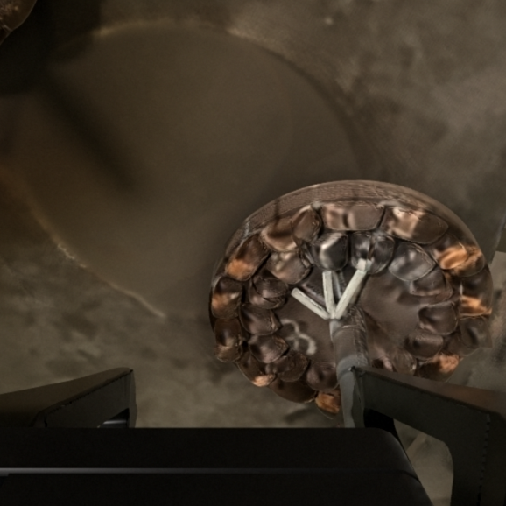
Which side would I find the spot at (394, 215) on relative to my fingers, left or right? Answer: Should be right.
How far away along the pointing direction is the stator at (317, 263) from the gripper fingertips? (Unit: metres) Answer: 0.114 metres more.
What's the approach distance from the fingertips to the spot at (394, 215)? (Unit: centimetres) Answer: 10.4 centimetres in the pointing direction.
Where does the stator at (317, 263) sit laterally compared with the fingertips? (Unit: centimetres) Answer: About 3.9 centimetres right.
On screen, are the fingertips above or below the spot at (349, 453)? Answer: In the frame, the fingertips are above the spot at (349, 453).
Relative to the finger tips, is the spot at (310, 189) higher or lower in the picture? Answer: In the picture, the spot at (310, 189) appears higher than the finger tips.
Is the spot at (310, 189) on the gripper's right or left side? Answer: Looks like right.
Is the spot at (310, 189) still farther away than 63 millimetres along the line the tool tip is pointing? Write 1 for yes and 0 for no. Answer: 1
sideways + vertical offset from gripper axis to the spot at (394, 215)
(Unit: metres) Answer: You'd move 0.070 metres right and 0.028 metres up.
